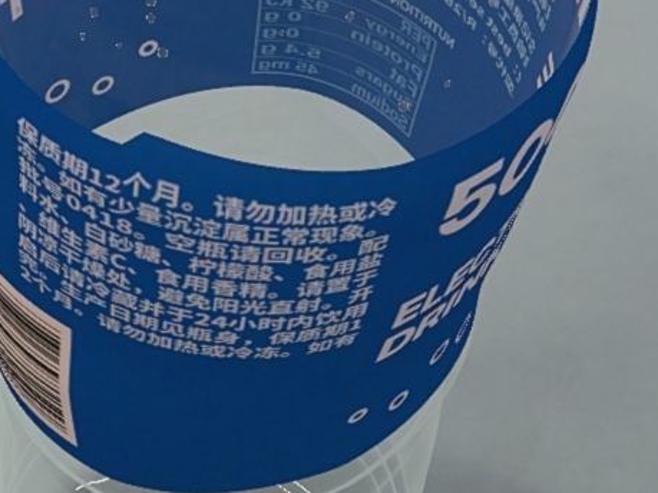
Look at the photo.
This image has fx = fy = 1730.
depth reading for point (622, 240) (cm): 34
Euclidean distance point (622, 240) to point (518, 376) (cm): 4
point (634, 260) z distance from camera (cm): 34
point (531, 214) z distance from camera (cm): 34
